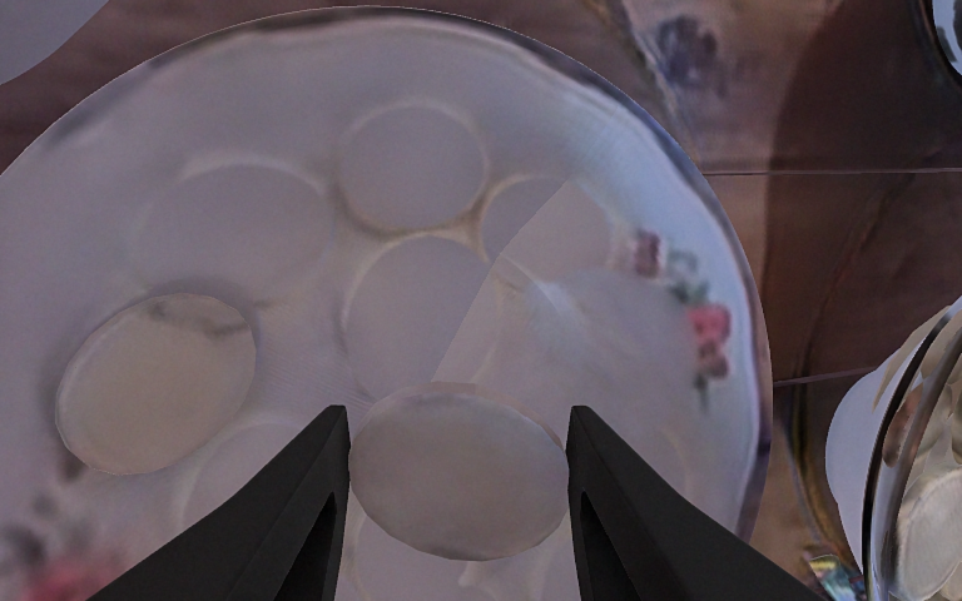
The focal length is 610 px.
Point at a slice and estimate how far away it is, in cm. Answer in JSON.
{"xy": [410, 476], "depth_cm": 11.1}
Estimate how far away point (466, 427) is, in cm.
10.6
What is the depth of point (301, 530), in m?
0.080
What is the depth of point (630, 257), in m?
0.186
